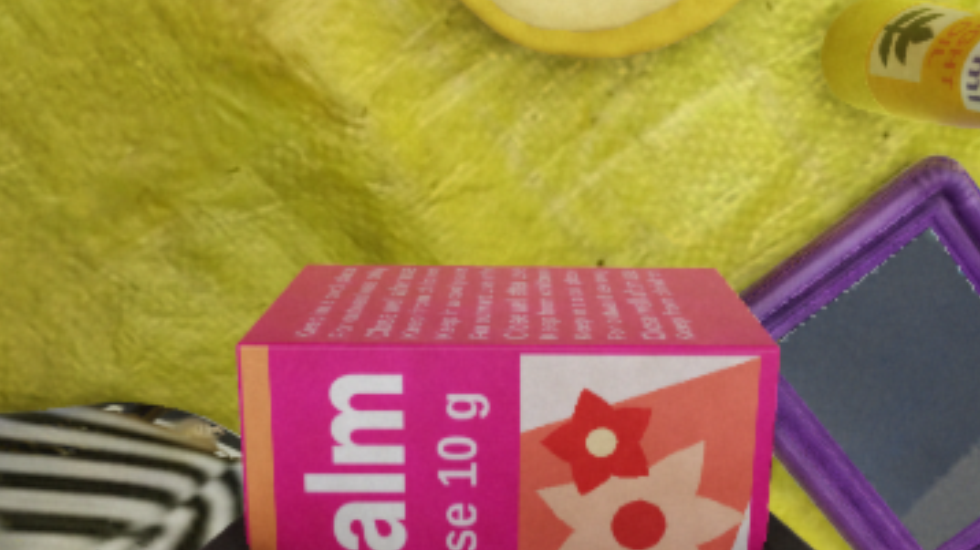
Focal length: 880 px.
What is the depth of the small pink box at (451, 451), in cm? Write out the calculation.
True span ≈ 5.3 cm
Edge pixels: (241, 451), (771, 451)
Span in the image = 771 - 241 = 530 px
Distance from the camera = focal length × true span / span in the image = 880 × 5.3 / 530 = 8.8 cm
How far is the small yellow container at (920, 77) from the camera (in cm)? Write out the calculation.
True span ≈ 2.6 cm
Edge pixels: (911, 119), (938, 3)
Span in the image = √((938 - 911)² + (119 - 3)²) = 119 px
Distance from the camera = focal length × true span / span in the image = 880 × 2.6 / 119 = 19.2 cm
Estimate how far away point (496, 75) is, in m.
0.240
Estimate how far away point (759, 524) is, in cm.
9.1
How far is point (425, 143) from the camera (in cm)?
23.6
